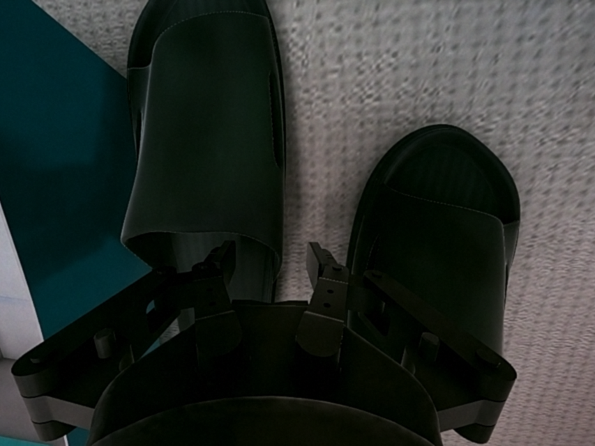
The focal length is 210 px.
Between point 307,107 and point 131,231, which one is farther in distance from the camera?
point 307,107

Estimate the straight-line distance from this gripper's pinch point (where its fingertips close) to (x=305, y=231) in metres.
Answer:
0.046

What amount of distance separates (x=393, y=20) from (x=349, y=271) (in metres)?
0.177

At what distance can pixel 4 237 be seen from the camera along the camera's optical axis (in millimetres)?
179

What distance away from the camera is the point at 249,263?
6.84 inches

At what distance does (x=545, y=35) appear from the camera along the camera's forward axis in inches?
6.09

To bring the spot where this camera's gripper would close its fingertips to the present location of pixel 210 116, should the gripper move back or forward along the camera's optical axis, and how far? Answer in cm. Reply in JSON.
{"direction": "back", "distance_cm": 4.7}

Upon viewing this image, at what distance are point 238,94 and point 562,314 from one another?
1.024 ft

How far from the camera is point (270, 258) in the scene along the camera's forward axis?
0.159m

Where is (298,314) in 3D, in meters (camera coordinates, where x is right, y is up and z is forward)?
(-0.001, -0.034, 0.079)

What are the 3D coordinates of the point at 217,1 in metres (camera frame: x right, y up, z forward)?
(-0.051, 0.137, 0.128)

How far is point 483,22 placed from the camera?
151 millimetres

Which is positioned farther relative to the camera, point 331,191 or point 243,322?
point 331,191

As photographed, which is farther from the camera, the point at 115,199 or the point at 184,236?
the point at 184,236

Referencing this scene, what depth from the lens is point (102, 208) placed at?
0.425 feet

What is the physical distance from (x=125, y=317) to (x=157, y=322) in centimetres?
2.4

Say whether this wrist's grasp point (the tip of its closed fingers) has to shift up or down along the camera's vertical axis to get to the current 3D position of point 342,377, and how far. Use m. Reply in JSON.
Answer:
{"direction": "down", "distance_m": 0.017}

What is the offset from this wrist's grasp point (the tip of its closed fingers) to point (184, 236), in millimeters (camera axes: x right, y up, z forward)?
(-79, 12, 23)

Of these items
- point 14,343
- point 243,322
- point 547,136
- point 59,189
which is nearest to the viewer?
point 243,322

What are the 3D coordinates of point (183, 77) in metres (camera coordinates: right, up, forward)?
(-0.060, 0.075, 0.103)

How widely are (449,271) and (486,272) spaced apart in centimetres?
2.0

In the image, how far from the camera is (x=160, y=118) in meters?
0.105

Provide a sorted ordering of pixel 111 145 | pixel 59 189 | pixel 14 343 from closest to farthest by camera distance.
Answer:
pixel 59 189
pixel 111 145
pixel 14 343

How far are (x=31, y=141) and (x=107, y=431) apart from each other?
0.423 feet

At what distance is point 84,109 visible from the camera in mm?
112

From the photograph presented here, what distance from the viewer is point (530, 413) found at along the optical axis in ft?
0.803

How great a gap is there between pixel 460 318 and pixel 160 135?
193 millimetres
